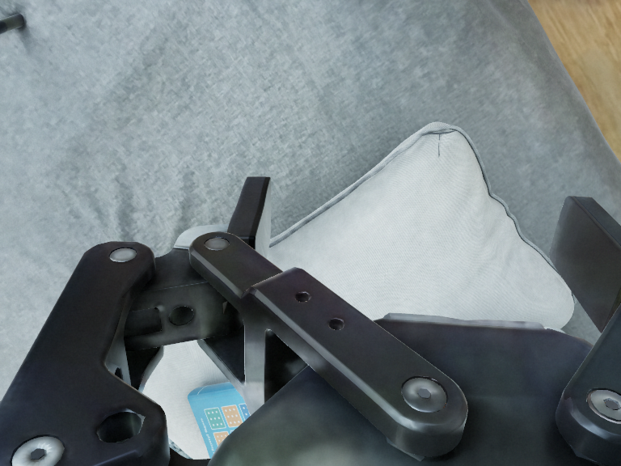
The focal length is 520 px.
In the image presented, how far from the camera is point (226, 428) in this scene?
0.79 meters

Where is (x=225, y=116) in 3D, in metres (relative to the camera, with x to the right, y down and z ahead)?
(-0.139, -0.190, 0.851)

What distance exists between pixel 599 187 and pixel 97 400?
923mm

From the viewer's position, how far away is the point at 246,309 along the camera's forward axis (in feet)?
0.31

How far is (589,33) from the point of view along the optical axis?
1131 millimetres

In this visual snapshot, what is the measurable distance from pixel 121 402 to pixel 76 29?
0.94 m

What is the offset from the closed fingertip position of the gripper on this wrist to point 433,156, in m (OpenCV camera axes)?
(0.118, -0.082, 0.464)

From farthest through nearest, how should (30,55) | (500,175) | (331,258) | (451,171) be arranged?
(30,55) → (500,175) → (331,258) → (451,171)

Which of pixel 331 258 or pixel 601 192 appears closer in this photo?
pixel 331 258

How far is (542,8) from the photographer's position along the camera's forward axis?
113.1 centimetres

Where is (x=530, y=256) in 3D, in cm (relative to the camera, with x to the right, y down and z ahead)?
(30.3, 3.2, 72.2)

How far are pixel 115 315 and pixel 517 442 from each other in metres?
0.07

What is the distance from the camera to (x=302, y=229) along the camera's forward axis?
2.419ft

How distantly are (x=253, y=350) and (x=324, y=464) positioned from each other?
0.106ft

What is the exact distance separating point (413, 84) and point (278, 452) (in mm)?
738

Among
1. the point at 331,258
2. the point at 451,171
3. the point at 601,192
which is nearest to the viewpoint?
the point at 451,171

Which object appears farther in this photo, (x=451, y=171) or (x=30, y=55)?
(x=30, y=55)

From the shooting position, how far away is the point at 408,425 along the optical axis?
0.07 metres

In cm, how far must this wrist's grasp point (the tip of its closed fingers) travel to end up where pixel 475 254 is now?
53.1

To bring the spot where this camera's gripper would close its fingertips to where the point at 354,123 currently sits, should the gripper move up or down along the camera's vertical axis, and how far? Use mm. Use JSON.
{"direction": "up", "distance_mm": 151}

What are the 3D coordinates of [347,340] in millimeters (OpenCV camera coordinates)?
(6, 16, 80)

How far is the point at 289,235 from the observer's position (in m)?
0.75

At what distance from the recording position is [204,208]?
91.9 centimetres

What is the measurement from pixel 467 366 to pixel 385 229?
573 mm

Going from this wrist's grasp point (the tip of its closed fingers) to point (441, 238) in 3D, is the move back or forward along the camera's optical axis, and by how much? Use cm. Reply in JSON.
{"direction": "forward", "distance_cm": 48.1}

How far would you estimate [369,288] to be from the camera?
676 mm
